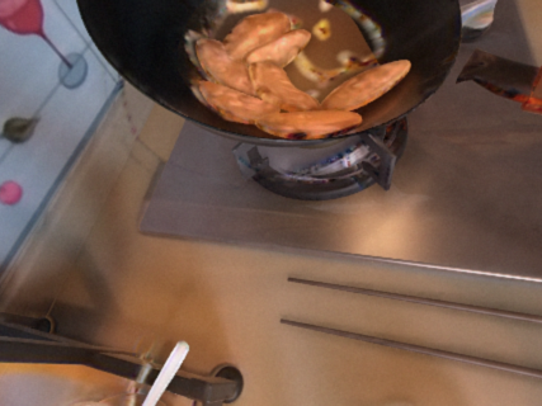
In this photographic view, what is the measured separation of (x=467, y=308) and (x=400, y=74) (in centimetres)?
19.4

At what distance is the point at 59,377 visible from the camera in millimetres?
240

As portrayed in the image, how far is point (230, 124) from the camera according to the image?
0.26 m

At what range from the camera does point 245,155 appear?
290 millimetres

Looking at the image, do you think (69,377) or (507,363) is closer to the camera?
(507,363)

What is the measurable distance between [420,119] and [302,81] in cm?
13.2

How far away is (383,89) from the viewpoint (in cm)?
25.5

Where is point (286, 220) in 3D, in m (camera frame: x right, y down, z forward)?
(0.015, 0.017, 0.295)

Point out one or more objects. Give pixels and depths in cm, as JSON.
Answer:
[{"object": "pan grate", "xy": [385, 154], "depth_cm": 24.5}, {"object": "chicken wing", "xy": [220, 98], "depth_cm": 26.1}, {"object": "dark brown chopsticks", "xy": [423, 350], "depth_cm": 22.1}]

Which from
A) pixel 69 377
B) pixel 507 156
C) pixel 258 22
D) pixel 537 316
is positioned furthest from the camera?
pixel 258 22

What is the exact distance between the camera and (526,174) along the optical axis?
10.69 inches

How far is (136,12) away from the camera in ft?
0.86

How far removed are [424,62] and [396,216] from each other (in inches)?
5.21

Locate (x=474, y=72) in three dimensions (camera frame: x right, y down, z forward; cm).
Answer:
(13.2, -8.5, 19.8)

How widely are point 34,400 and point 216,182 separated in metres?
0.25

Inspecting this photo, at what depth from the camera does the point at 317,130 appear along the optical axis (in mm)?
234

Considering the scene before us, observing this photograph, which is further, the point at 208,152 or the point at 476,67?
the point at 208,152

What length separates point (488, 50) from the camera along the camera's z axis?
353 mm
